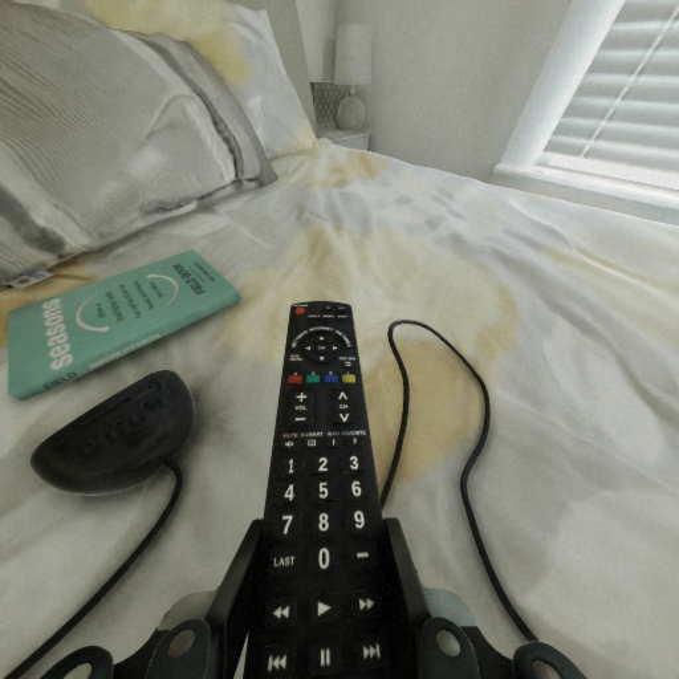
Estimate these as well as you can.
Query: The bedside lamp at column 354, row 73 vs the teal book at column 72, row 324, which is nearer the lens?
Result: The teal book
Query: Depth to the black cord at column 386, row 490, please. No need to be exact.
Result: 0.19 m
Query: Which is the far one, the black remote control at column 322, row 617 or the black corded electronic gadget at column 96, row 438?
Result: The black corded electronic gadget
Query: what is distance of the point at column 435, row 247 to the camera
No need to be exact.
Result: 0.46 m
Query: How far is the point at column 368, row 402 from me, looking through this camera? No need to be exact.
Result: 0.25 m
